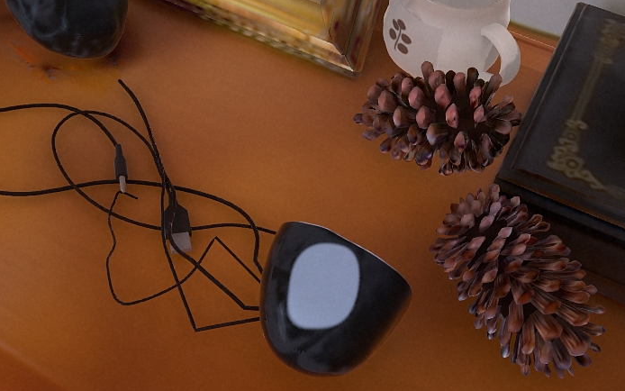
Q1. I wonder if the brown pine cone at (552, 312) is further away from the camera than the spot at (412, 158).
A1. No.

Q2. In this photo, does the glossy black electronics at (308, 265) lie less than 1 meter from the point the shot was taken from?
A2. Yes.

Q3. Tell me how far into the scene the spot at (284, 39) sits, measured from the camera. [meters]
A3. 0.625 meters.

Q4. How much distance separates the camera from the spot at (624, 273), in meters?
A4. 0.492 meters.

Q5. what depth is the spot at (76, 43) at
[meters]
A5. 0.569 meters.

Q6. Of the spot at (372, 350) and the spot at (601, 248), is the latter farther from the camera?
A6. Yes.

